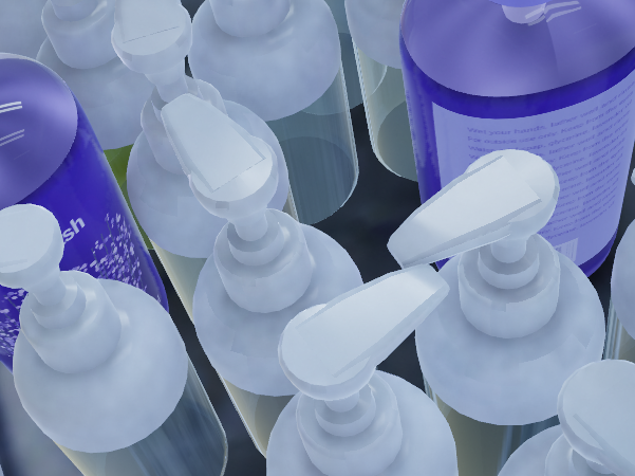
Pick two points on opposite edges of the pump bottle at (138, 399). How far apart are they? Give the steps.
Real span ≈ 5.0 cm
Edge pixels: (61, 449), (192, 364)
Span in the image = √((192 - 61)² + (449 - 364)²) = 156 px
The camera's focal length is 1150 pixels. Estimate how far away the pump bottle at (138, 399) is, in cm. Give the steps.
Distance = focal length × real span / span in the image = 1150 × 5.0 / 156 = 36.9 cm
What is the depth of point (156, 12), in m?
0.332
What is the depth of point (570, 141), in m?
0.346
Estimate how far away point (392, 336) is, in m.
0.266
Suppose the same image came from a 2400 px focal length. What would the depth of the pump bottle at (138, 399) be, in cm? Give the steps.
Distance = focal length × real span / span in the image = 2400 × 5.0 / 156 = 76.9 cm
